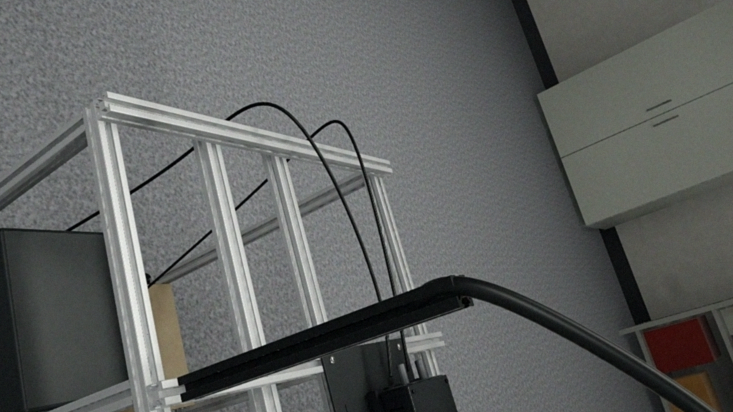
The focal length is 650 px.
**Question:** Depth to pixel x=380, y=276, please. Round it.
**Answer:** 195 cm

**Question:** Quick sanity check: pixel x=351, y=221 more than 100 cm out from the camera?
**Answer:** no

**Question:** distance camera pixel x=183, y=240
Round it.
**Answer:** 139 cm

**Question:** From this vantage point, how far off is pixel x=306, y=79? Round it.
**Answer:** 204 cm

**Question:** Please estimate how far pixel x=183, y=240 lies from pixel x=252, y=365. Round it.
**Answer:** 96 cm

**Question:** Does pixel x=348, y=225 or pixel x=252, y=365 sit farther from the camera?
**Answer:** pixel x=348, y=225

